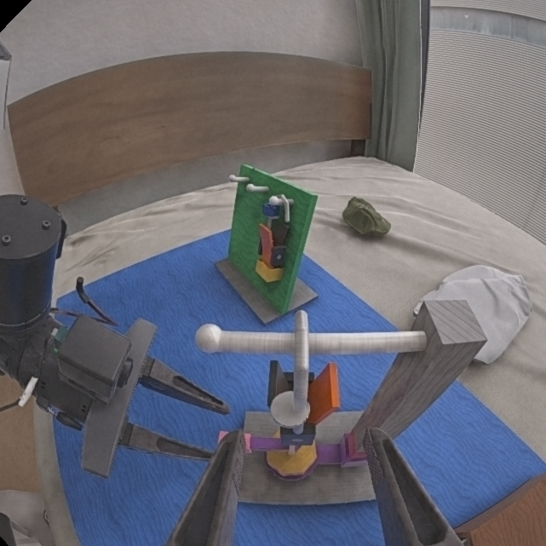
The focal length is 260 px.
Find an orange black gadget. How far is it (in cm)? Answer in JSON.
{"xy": [277, 254], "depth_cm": 33.0}
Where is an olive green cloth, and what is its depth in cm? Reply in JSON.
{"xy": [365, 214], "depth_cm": 57.4}
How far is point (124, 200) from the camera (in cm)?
84.3
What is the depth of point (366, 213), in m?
0.576
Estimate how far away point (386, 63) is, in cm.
90.7
